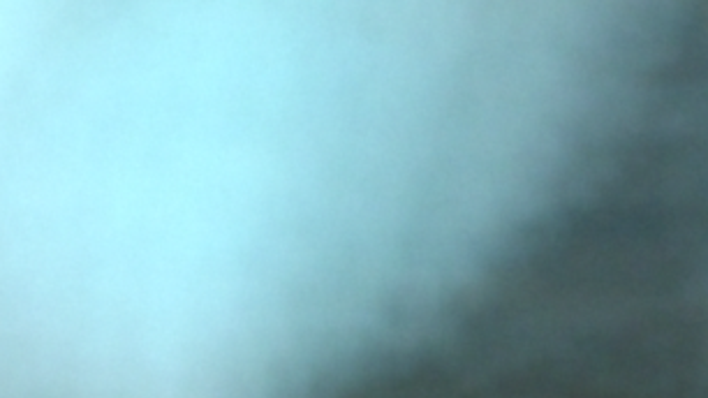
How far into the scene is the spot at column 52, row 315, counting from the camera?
Around 7.2 cm.
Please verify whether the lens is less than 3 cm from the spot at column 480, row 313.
no
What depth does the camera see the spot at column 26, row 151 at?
It's about 7.4 cm away.
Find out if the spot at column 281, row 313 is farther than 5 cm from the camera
yes
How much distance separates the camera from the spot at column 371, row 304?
About 6.9 cm.
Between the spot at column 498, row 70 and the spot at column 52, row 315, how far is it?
2.6 cm
